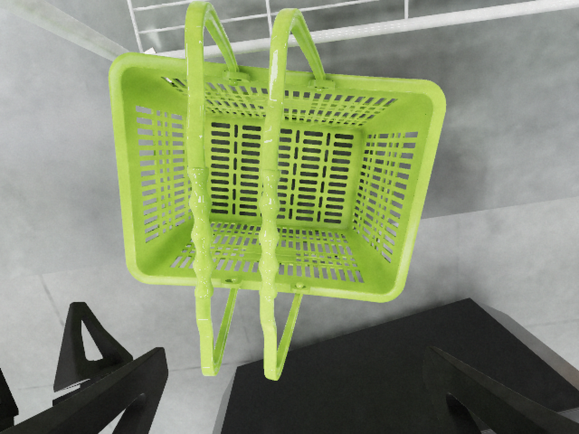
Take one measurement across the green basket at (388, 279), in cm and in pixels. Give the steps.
True size ~ 17.3 cm
Edge pixels: (259, 317), (283, 9)
Size in pixels = sqrt((283 - 259)**2 + (317 - 9)**2) = 309 px
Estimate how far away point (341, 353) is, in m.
0.47
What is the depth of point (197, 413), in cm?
62.1
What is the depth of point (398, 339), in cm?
45.6
